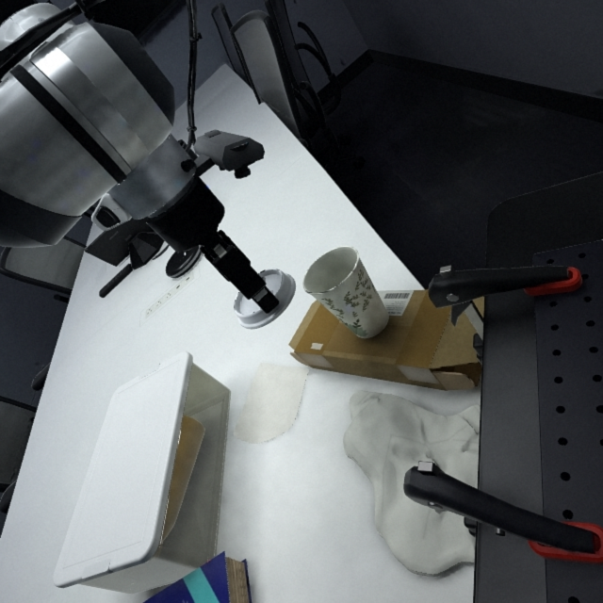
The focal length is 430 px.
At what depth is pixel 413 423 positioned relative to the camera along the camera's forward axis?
0.535m

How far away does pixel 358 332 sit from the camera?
610 mm

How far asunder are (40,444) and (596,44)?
2.096 metres

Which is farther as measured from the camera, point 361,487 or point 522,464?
point 361,487

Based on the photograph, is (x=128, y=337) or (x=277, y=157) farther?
(x=277, y=157)

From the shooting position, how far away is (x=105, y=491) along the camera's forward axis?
652 mm

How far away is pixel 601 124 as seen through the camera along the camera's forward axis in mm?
1631

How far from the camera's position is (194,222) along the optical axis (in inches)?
17.64

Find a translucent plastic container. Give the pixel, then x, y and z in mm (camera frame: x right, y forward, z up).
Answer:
(187, 519), at (-158, 603, -303)

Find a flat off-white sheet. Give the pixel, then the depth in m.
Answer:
(274, 388), 0.756 m

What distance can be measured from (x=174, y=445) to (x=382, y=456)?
302mm

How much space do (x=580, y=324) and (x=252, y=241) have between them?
88.8 centimetres

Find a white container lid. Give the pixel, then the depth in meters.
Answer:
[155,397], 0.726 meters

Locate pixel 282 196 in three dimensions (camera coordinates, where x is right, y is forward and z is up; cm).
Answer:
(-5.4, 120.7, 29.2)

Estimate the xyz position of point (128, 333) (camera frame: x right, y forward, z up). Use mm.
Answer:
(-508, 1274, -93)

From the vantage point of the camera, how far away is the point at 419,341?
1.833 feet

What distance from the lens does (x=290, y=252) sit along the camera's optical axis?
100.0 cm

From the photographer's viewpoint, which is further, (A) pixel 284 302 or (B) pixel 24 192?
(A) pixel 284 302

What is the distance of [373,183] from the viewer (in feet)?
7.662

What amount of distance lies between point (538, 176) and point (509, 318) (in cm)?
152.6

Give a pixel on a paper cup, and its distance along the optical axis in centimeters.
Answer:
(336, 277), 62.4 centimeters
